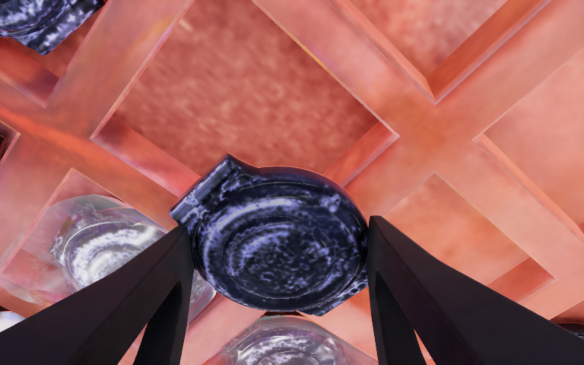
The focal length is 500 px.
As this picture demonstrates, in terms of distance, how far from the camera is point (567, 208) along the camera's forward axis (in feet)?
0.553

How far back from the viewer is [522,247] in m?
0.160

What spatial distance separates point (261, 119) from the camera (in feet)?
0.494

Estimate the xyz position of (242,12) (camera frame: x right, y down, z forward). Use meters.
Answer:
(-0.013, -0.045, 0.133)

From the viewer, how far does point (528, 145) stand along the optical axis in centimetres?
15.5

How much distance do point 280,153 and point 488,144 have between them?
6.3 cm

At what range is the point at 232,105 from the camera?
148mm

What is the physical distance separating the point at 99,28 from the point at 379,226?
3.28 inches

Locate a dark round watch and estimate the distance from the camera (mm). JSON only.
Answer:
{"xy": [281, 235], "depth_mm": 121}

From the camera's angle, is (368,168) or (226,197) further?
(368,168)

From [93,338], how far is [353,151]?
9.9cm

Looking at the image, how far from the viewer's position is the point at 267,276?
5.07 inches

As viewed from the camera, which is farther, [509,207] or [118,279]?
[509,207]

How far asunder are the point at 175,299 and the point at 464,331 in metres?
0.074

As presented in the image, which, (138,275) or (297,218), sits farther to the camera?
(297,218)

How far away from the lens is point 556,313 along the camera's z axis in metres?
0.178

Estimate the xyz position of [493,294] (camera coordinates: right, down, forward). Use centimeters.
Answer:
(3.2, 1.8, 7.8)

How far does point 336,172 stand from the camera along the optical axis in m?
0.154
